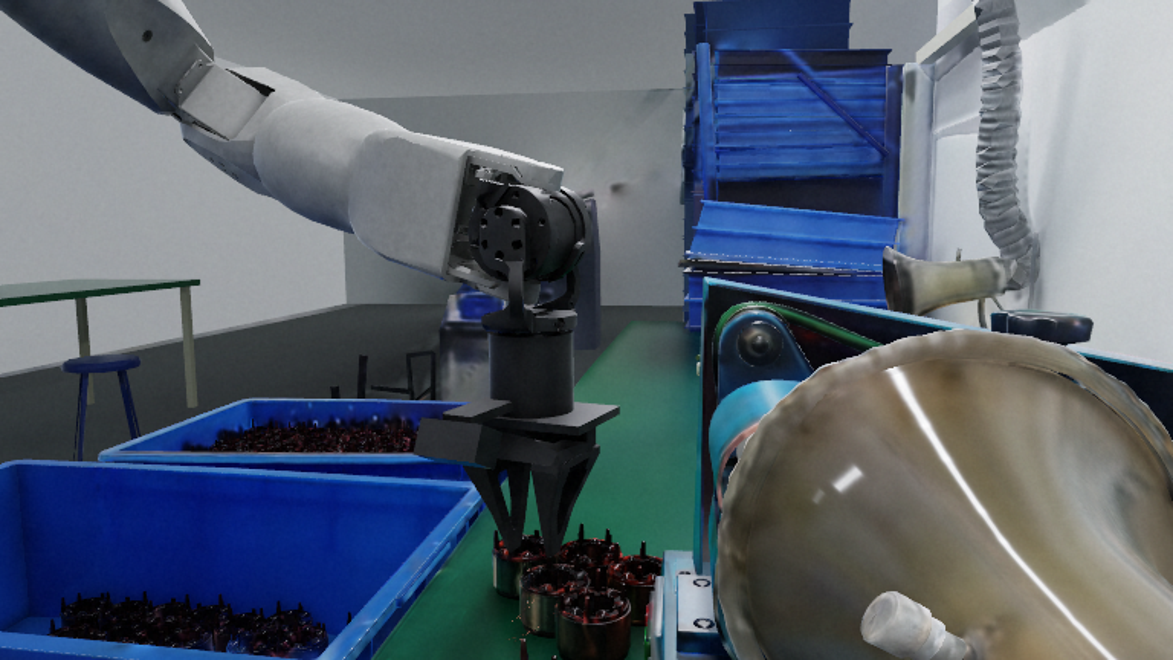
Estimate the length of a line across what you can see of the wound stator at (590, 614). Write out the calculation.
Real size ≈ 4.7 cm
Edge pixels: (555, 614), (630, 614)
Size in the image = 630 - 555 = 75 px
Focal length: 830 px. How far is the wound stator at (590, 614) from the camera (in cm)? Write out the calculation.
Distance = focal length · real size / size in the image = 830 · 4.7 / 75 = 52.0 cm
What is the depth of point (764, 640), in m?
0.329
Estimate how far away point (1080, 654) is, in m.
0.187
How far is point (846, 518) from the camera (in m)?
0.286
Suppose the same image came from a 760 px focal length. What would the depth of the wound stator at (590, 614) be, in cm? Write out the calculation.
Distance = focal length · real size / size in the image = 760 · 4.7 / 75 = 47.6 cm
